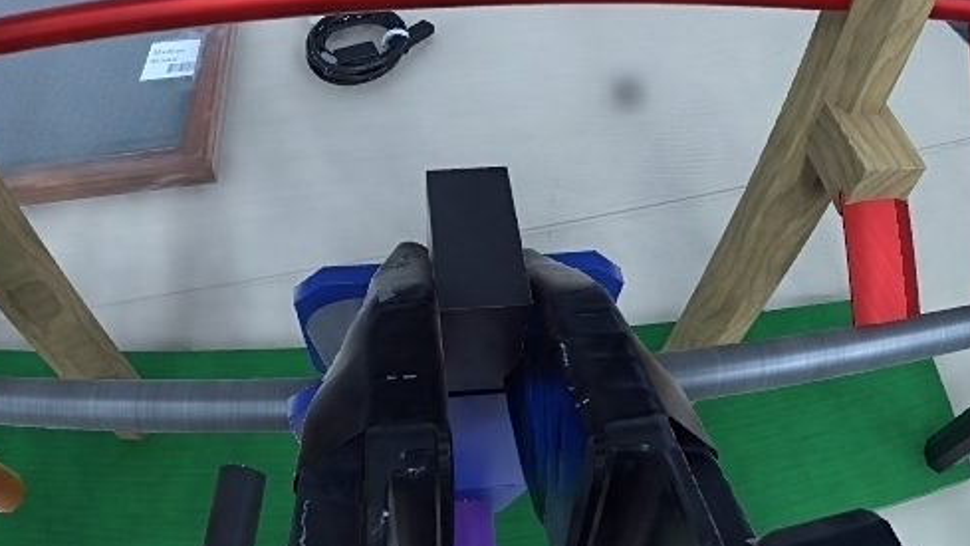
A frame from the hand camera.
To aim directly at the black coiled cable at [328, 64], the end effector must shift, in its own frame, down.
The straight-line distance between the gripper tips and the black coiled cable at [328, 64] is 32 cm.
